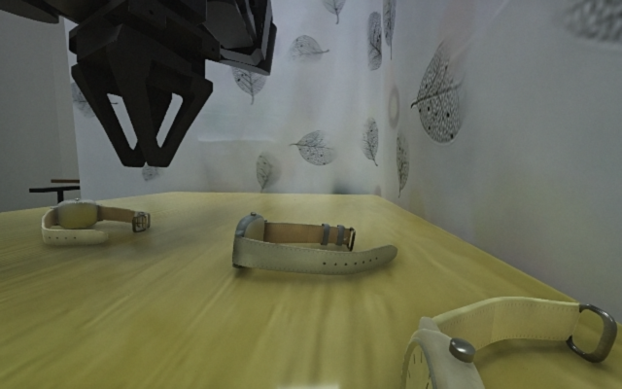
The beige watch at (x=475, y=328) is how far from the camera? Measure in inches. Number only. 2.8
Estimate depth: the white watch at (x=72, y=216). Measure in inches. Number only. 9.8
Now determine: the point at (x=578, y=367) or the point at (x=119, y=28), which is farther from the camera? point at (x=119, y=28)
